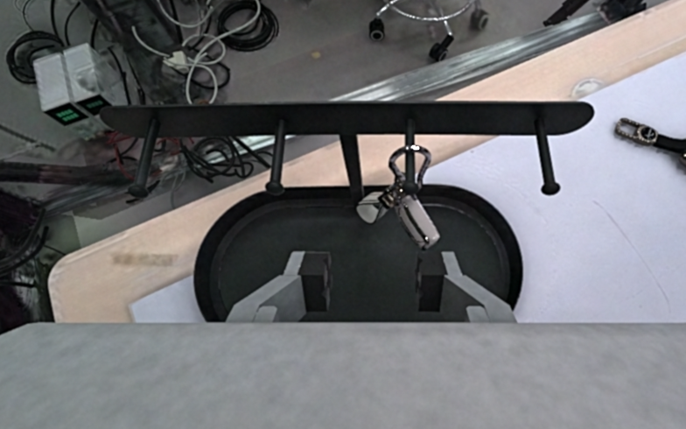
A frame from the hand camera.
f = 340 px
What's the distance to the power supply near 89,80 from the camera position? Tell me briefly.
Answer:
That's 108.7 centimeters.
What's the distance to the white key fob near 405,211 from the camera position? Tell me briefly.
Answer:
The depth is 21.5 centimeters.
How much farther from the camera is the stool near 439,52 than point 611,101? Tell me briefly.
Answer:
It's 77.6 centimeters farther away.
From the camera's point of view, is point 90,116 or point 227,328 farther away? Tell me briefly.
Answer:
Point 90,116 is further away.
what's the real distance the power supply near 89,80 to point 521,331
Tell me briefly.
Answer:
I'd say 132.6 centimeters.
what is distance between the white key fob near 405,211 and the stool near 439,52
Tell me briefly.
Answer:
It's about 111.3 centimeters.
